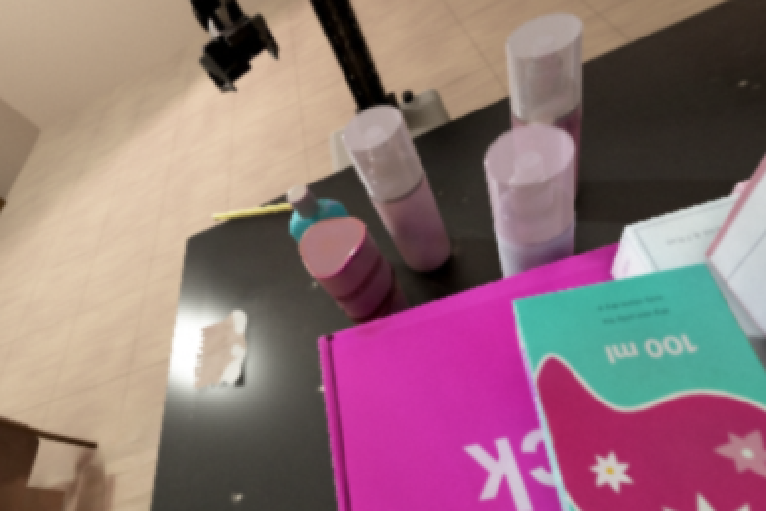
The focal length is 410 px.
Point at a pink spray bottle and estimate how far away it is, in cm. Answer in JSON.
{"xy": [425, 245], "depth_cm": 39.4}
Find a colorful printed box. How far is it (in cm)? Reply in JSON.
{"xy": [650, 407], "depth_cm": 13.0}
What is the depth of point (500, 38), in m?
1.885
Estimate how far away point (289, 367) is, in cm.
44.3
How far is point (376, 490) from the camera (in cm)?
24.4
